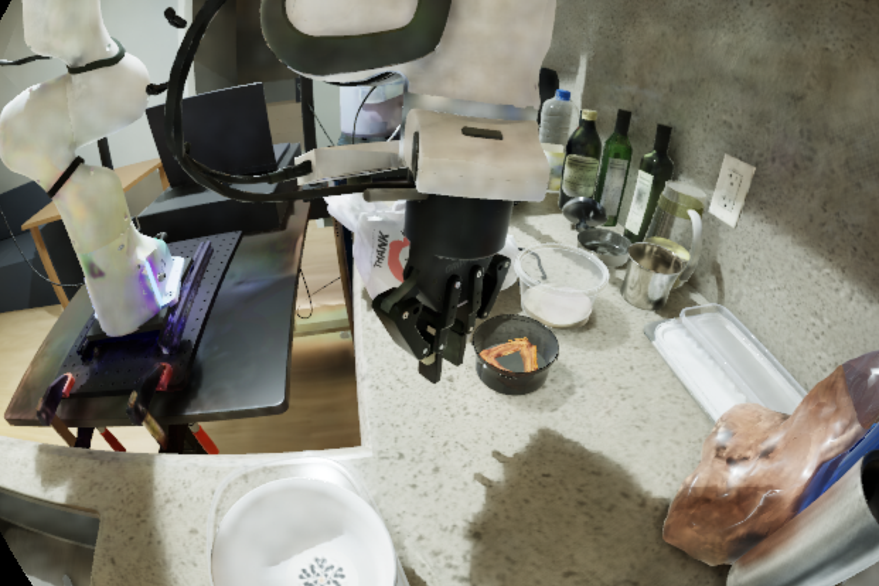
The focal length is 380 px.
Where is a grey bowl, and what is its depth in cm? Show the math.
Location: (504, 324)
Endpoints: (475, 355), (559, 355)
Size in the image = 559 - 475 = 84 px
Real size ≈ 10.3 cm
Distance = focal length · real size / size in the image = 380 · 10.3 / 84 = 46.6 cm
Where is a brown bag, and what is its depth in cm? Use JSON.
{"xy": [722, 493], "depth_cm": 28.3}
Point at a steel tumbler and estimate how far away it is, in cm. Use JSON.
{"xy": [801, 554], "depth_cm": 16.0}
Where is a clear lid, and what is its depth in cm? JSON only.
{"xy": [746, 363], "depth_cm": 48.3}
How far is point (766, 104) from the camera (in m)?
0.45
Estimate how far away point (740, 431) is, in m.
0.33
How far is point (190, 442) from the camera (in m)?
0.48
